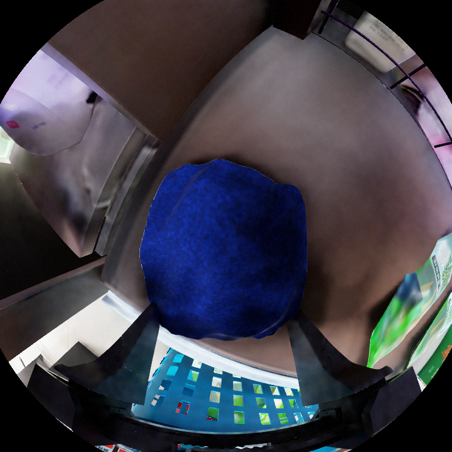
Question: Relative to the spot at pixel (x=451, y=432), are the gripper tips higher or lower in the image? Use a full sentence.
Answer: In the image, the gripper tips appear higher than the spot at pixel (x=451, y=432).

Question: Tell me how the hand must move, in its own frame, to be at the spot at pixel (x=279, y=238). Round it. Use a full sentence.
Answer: The fingertips will meet the spot at pixel (x=279, y=238) after a gripper-frame move of 3 cm to the right, 5 cm up and 1 cm forward.

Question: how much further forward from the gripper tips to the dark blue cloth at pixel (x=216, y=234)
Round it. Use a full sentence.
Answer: Ignoring sideways offset, the dark blue cloth is ahead of the fingertips along the gripper's axis by 1 cm.

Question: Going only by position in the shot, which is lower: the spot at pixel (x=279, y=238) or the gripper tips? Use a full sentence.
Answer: The gripper tips are lower in the shot.

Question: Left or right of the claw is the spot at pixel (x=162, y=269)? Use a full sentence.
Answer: From the hand's current position, the spot at pixel (x=162, y=269) is to the left.

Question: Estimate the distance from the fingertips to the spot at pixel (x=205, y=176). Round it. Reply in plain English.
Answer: Straight-line range from the fingertips to the spot at pixel (x=205, y=176): 8 cm.

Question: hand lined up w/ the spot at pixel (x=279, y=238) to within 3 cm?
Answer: nope

